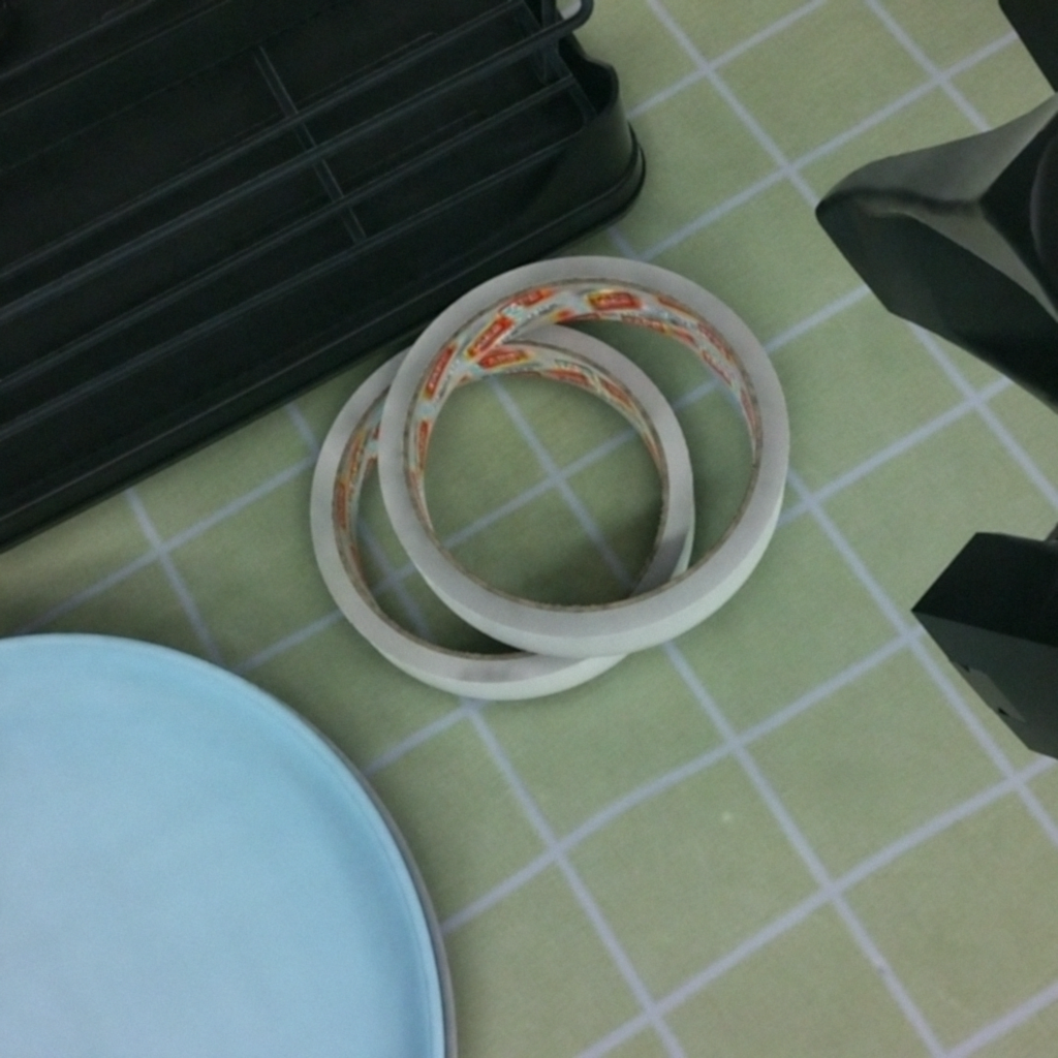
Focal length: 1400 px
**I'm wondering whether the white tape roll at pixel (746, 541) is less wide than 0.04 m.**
no

